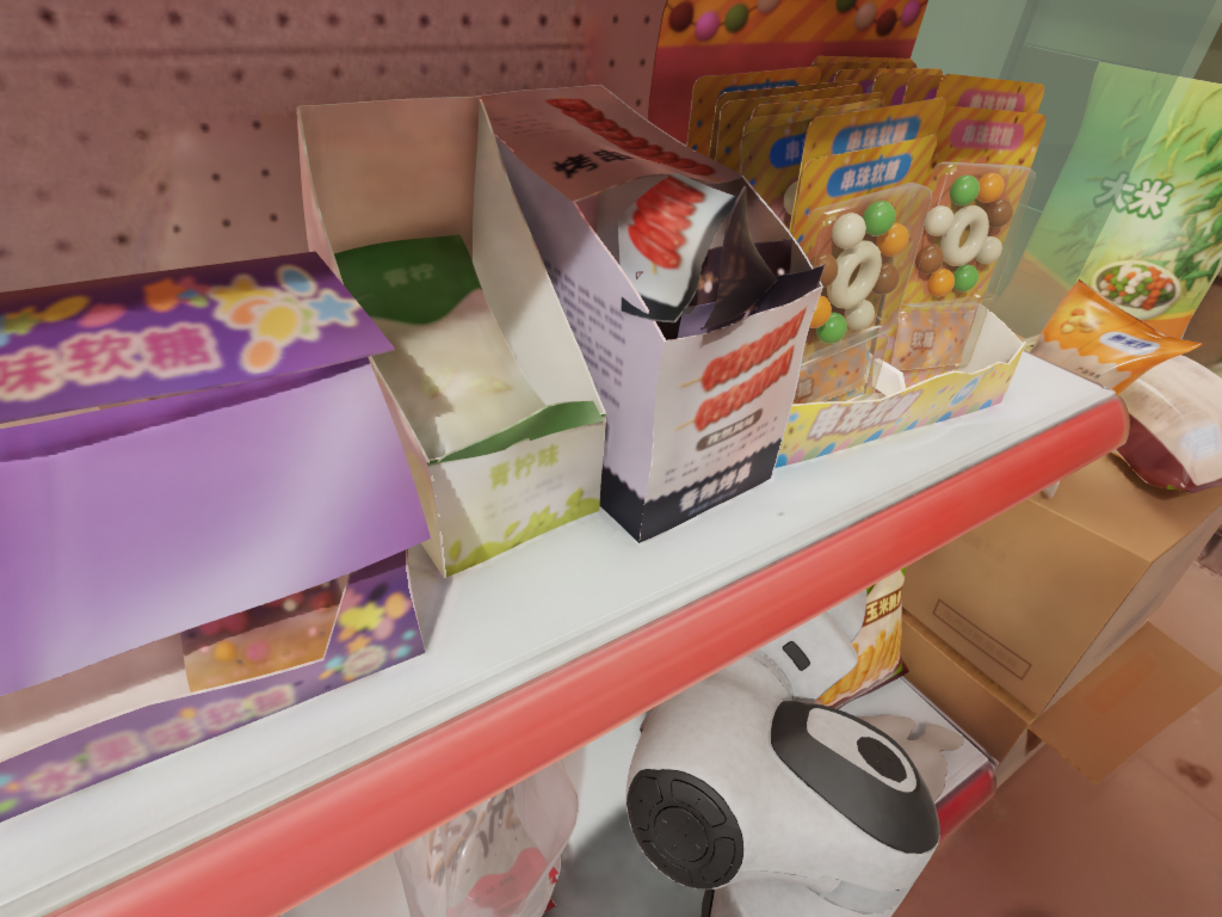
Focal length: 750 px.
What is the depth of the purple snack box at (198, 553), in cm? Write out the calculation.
True size ≈ 16.9 cm
Edges: (163, 271), (222, 734)
Size in the image = √((222 - 163)² + (734 - 271)²) = 467 px
Distance = focal length · true size / size in the image = 750 · 16.9 / 467 = 27.1 cm
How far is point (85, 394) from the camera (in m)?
0.22
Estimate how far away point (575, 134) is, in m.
0.38
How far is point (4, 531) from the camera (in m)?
0.23
